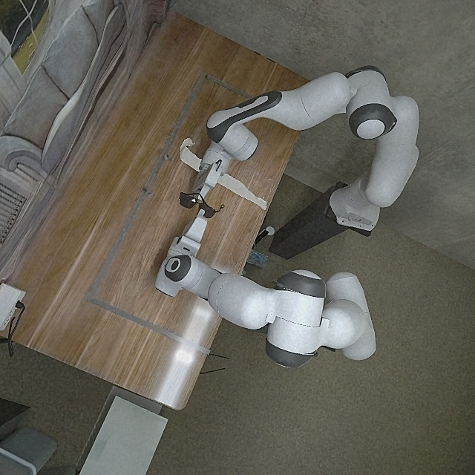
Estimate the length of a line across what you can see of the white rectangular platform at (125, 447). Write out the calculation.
Real size ≈ 27.2 cm
Endpoints: (98, 434), (151, 459)
Size in pixels = sqrt((151 - 98)^2 + (459 - 434)^2) = 59 px
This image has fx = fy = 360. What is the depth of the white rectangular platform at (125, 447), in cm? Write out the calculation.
Distance from the camera = focal length * real size / size in pixels = 360 * 27.2 / 59 = 166.0 cm
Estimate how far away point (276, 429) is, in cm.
213.3
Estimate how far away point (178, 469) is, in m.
1.99
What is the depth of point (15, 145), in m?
0.93
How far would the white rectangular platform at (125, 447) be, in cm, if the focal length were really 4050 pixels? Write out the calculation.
Distance from the camera = focal length * real size / size in pixels = 4050 * 27.2 / 59 = 1867.1 cm
